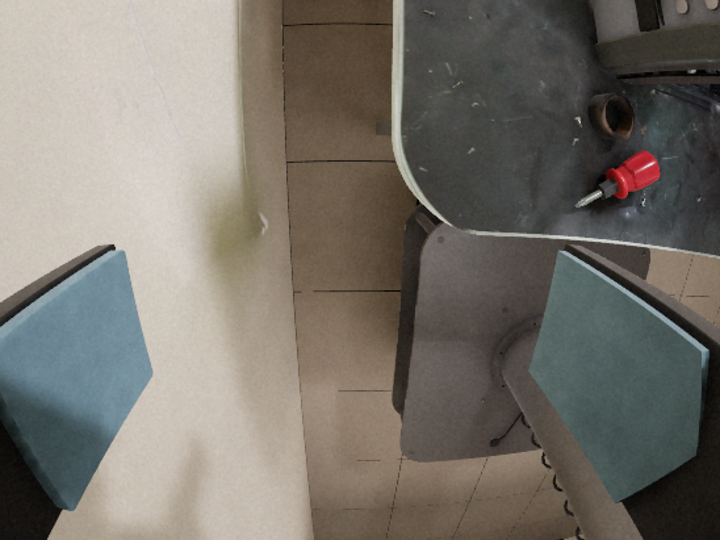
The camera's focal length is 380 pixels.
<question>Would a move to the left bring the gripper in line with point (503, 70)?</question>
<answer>Nope.</answer>
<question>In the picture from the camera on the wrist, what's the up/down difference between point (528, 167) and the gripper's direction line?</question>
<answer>2.3 cm up.</answer>
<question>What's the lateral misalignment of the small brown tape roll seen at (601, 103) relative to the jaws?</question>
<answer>20.4 cm right.</answer>
